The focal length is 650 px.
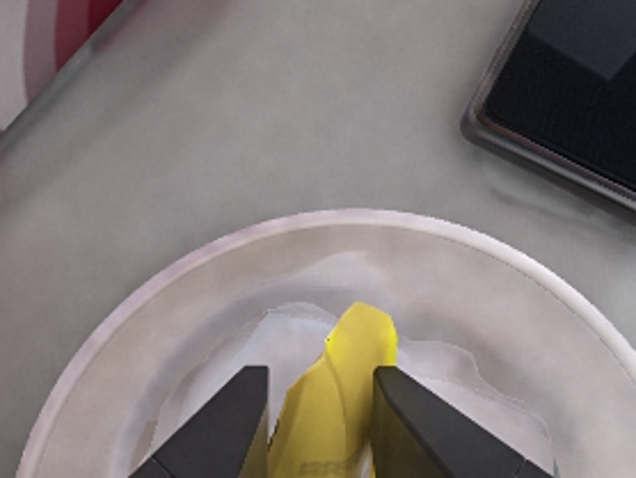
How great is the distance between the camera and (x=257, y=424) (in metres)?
0.08

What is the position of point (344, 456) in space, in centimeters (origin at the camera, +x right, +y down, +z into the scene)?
(0.4, 3.3, 10.0)

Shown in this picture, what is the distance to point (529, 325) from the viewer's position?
0.13 metres

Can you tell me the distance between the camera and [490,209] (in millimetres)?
206

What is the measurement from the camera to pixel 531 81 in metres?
0.20

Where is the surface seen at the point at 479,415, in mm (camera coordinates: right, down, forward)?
(33, 36, 136)

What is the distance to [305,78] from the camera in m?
0.21

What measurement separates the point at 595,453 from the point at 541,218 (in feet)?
0.30

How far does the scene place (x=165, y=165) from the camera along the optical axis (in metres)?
0.20

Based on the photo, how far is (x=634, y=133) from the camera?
0.661 ft

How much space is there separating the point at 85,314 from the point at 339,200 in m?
0.08

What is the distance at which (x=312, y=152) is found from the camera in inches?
8.13

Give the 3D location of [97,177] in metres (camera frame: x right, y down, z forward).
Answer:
(-0.071, -0.020, 0.202)

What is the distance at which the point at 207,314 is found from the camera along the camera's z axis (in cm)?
13.8

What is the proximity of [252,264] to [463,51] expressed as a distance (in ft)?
0.43
